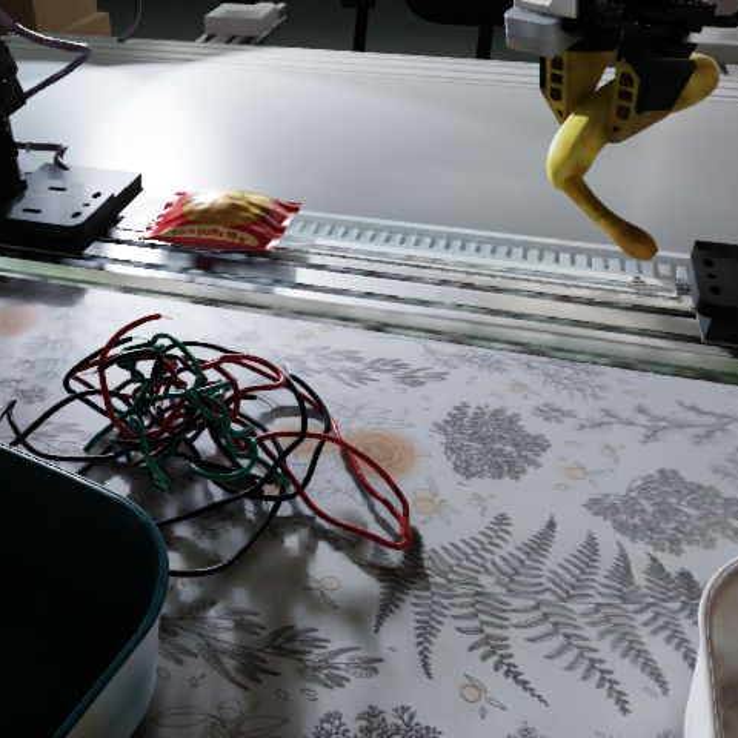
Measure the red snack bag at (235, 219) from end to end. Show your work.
Actual size ≈ 10.4 cm
Endpoints: (155, 219), (292, 219)
Apparent size = 292 - 155 = 137 px
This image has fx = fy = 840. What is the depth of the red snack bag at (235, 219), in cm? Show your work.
Depth = focal length * actual size / apparent size = 840 * 10.4 / 137 = 63.8 cm
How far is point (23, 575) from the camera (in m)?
0.364
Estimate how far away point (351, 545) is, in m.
0.382
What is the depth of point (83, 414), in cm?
46.5
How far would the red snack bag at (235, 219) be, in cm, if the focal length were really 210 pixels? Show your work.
Depth = focal length * actual size / apparent size = 210 * 10.4 / 137 = 15.9 cm
